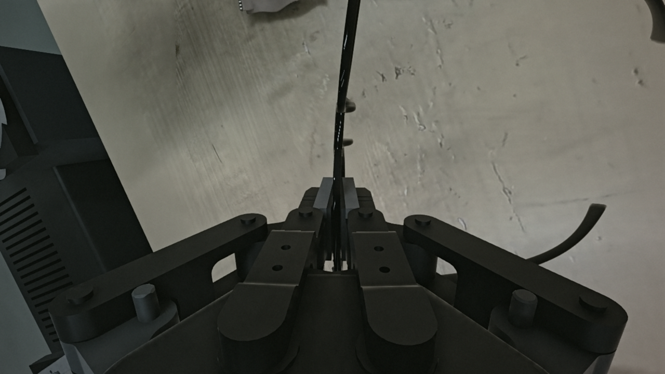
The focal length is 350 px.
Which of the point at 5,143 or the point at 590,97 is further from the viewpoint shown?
the point at 5,143

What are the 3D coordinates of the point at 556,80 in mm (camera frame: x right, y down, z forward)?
(175, -83, 270)

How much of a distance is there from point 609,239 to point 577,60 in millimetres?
145

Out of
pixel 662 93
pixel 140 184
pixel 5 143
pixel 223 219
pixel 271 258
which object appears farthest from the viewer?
pixel 5 143

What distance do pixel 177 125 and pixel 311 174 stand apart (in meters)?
0.17

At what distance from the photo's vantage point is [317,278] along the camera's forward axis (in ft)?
0.28

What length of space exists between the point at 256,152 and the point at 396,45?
0.17 metres

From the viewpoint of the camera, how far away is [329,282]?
84 millimetres

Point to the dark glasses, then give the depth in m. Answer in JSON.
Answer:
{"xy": [345, 70], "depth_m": 0.114}

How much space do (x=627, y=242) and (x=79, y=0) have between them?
60.1 cm

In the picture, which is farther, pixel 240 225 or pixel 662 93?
pixel 662 93

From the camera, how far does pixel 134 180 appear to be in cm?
42.8

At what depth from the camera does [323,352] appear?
64mm

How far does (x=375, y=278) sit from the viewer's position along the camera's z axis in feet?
0.25

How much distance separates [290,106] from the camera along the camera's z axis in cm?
34.4

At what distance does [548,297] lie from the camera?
76mm

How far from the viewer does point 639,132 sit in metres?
0.26

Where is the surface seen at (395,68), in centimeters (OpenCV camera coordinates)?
(5.6, -10.5, 30.6)
